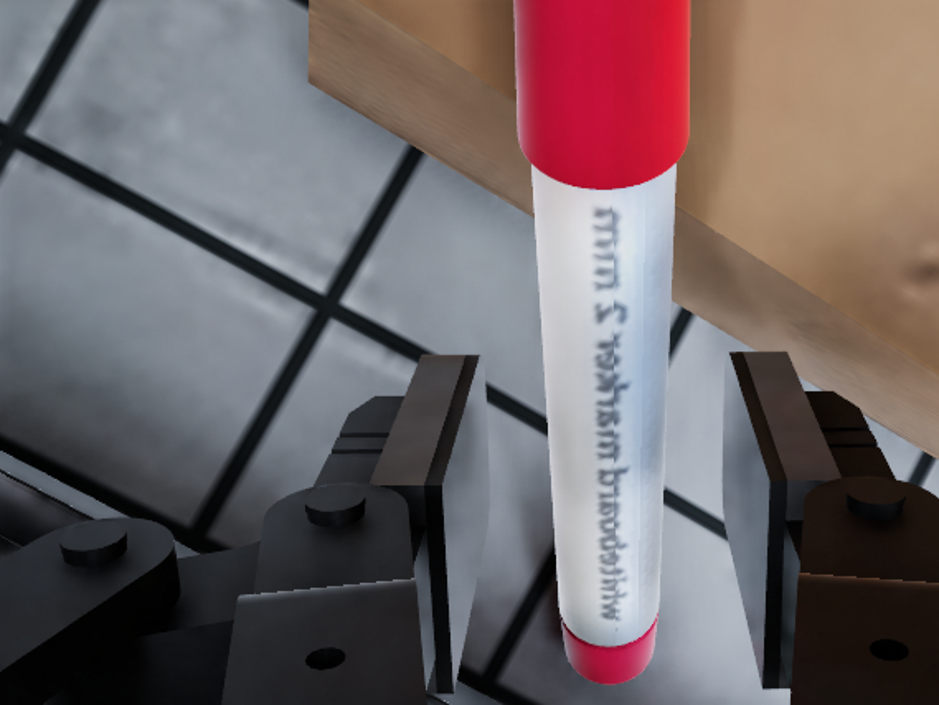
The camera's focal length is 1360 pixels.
Query: If the end effector travels 9.5 centimetres straight along where it's pointed, does it stop short of the surface at x=736, y=321?
Result: No
Query: I'd like the distance from the camera to the surface at x=406, y=75. (in cm) Number only.
Result: 15.6
Query: In the camera's picture, would you move the gripper up or down to point at the surface at x=406, y=75?
Result: up
Query: To get my fingers lined up with the surface at x=406, y=75, which way and how far do I move sideways, in cm?
Result: 2.2 left
Query: From where the fingers are now, what move reaches the surface at x=571, y=515? Give all three directions. (in cm)
Result: 0.4 left, then 1.3 down, then 0.9 forward
Query: So if I just push forward from here, do I pass within 4 centimetres of the surface at x=736, y=321?
Result: Yes
